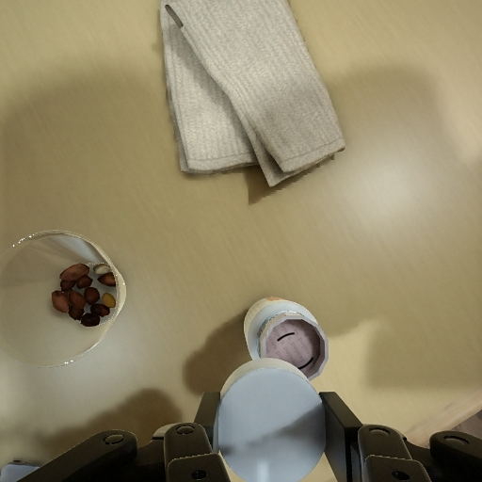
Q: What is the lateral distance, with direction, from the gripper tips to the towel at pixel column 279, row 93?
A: 2.1 cm to the right
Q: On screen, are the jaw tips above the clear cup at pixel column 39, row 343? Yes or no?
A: No
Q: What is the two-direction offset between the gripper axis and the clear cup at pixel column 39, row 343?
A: 15.4 cm to the left, 1.5 cm up
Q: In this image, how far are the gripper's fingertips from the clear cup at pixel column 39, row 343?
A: About 17.7 cm
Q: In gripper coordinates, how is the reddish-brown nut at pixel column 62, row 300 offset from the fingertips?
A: 15.5 cm to the left, 4.3 cm up, 11.3 cm forward
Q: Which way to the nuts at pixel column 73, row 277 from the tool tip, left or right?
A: Left
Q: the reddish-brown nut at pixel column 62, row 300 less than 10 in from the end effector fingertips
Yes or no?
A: Yes
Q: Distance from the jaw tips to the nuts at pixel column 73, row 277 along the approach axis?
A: About 11.7 cm
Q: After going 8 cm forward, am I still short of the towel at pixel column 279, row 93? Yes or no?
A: Yes
